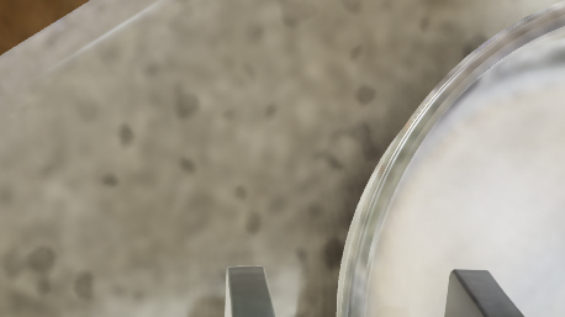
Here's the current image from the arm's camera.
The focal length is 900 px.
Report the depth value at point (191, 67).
Around 18.6 cm.
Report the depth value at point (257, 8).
Around 18.9 cm.
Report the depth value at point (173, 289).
Around 18.9 cm.
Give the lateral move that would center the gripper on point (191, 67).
Left: 3.1 cm.
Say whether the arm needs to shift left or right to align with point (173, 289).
Left.
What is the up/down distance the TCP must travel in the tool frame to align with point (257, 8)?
Up: 5.3 cm.
